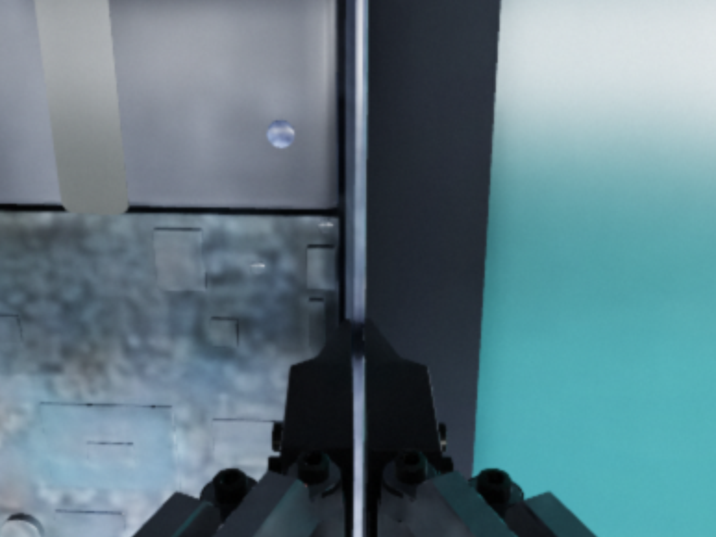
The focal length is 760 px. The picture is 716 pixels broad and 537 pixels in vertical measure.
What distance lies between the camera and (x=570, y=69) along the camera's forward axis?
20.9cm

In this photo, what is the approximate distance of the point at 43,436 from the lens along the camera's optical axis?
0.207 m

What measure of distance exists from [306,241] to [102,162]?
5.1 centimetres

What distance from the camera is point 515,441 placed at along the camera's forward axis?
0.258 m

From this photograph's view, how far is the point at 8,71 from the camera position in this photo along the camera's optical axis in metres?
0.167

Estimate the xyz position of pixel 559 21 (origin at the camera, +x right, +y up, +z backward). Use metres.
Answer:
(0.055, 0.067, -0.204)

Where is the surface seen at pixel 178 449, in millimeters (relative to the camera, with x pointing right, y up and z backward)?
(-49, -49, -207)

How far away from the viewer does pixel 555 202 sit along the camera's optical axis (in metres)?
0.225

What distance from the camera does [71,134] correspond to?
0.565ft

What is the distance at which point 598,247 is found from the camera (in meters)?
0.230

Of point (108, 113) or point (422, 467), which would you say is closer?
point (422, 467)

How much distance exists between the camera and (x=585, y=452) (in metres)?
0.260

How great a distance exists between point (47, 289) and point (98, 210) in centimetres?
2.7

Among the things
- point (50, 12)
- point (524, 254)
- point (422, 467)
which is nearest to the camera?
point (422, 467)

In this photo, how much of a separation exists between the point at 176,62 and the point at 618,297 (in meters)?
0.151

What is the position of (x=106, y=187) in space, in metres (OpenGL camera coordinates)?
(-0.059, 0.019, -0.177)

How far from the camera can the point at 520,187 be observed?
0.223 meters

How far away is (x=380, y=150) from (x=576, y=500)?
0.144m

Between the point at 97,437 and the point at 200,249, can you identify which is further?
the point at 97,437

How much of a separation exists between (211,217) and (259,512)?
9.1 centimetres

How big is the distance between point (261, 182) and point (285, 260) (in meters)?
0.020

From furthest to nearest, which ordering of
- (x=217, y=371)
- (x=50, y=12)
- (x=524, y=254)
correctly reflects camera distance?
(x=524, y=254) > (x=217, y=371) > (x=50, y=12)

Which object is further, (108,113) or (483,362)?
(483,362)
